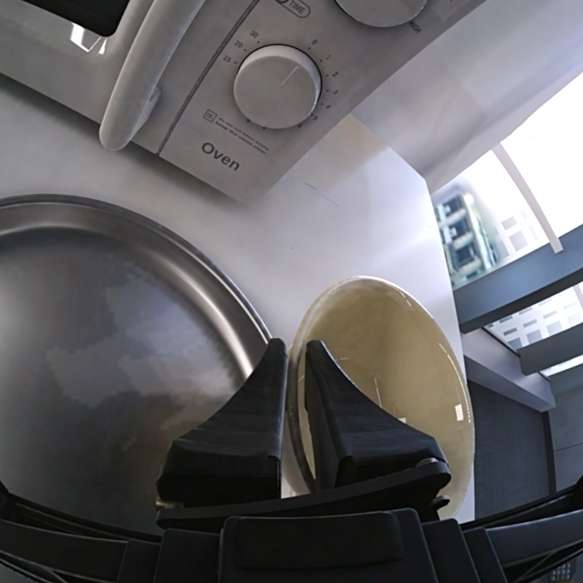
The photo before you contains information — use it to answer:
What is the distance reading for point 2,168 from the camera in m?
0.149

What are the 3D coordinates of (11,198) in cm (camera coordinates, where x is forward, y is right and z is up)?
(13.2, -14.8, 4.7)

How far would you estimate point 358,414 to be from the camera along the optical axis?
7.6 centimetres

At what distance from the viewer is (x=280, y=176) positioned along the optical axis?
0.218m

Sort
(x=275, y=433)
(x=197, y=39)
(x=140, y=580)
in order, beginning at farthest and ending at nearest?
(x=197, y=39)
(x=275, y=433)
(x=140, y=580)

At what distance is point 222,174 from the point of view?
0.216m

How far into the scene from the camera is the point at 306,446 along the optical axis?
0.522 feet

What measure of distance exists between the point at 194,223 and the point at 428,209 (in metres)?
0.449

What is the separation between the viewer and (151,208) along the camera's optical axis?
0.696 feet

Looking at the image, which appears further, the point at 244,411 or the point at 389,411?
the point at 389,411

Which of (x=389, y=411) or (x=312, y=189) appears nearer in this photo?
(x=389, y=411)

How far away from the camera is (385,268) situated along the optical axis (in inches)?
14.42

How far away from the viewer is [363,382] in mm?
198

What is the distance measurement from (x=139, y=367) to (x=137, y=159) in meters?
0.149

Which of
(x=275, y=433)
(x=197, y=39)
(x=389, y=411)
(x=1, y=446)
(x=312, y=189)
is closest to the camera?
(x=275, y=433)

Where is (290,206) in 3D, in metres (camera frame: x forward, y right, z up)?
(0.305, -0.001, 0.078)

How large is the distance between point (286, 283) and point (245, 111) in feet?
0.447

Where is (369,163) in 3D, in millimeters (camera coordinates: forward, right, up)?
(463, 113, 187)

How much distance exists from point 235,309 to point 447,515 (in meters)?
0.164

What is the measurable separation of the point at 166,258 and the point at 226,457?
162mm

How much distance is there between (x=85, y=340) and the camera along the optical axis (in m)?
0.154

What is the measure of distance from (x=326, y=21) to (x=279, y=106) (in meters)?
0.051

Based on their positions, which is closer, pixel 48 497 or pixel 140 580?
pixel 140 580
